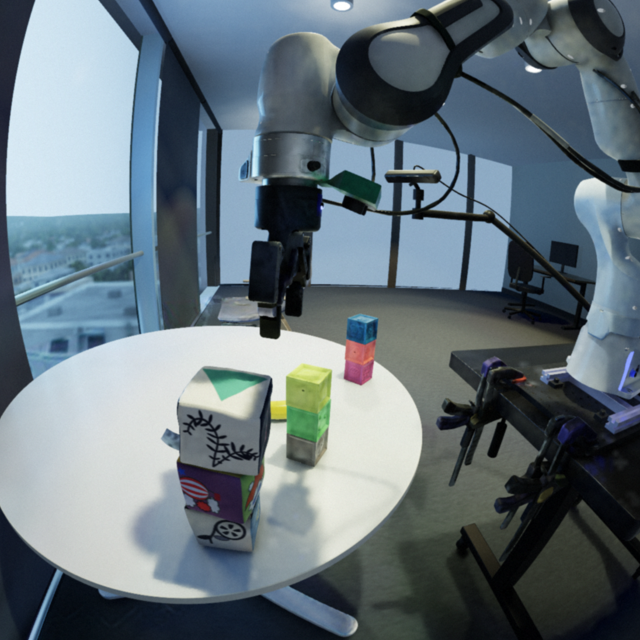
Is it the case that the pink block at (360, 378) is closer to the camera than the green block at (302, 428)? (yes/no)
no
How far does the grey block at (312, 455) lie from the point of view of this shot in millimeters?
Roughly 519 millimeters from the viewpoint.
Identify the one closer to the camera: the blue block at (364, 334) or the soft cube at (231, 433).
the soft cube
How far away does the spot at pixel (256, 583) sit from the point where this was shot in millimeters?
Around 304 millimeters.
